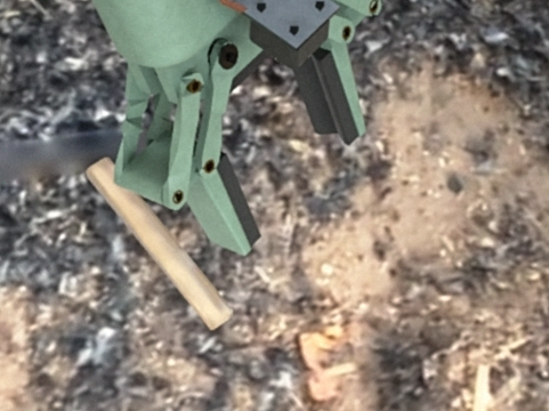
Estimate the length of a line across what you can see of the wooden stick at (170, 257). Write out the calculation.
Actual span ≈ 11.9 cm
Opposite edges: (94, 163), (223, 322)
Span in pixels = sqrt((223 - 94)^2 + (322 - 163)^2) = 205 px
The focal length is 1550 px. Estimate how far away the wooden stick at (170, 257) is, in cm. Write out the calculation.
Distance = focal length * actual span / span in pixels = 1550 * 11.9 / 205 = 90.0 cm
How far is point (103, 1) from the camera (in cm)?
58.0
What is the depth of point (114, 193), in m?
0.863
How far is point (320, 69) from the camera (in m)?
0.680
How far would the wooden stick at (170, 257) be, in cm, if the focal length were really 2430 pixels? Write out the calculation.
Distance = focal length * actual span / span in pixels = 2430 * 11.9 / 205 = 141.1 cm
